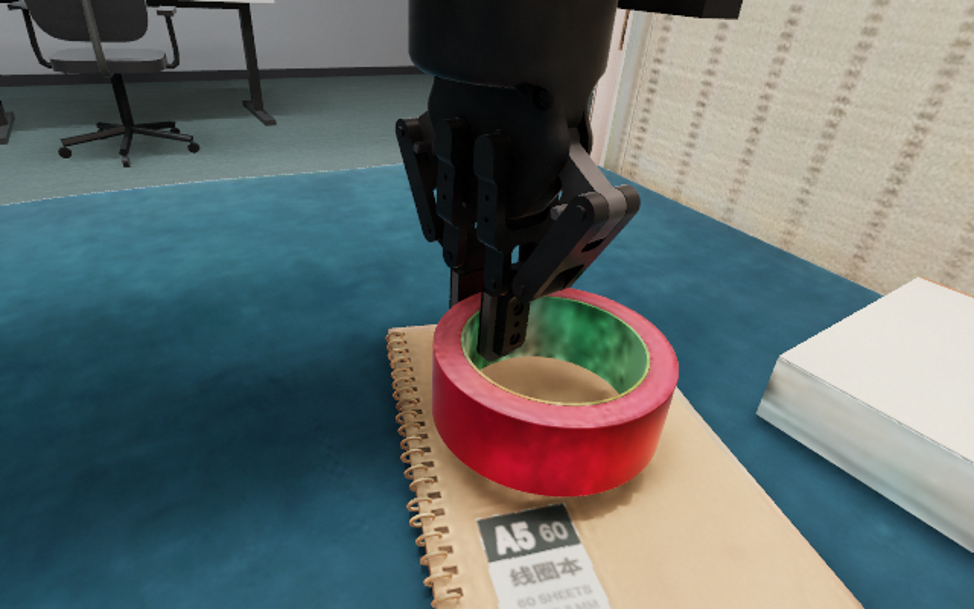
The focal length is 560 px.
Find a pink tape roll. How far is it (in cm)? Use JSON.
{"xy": [563, 442], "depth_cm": 19.9}
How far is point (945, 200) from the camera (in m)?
0.44
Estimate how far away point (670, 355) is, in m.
0.24
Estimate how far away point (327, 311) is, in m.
0.35
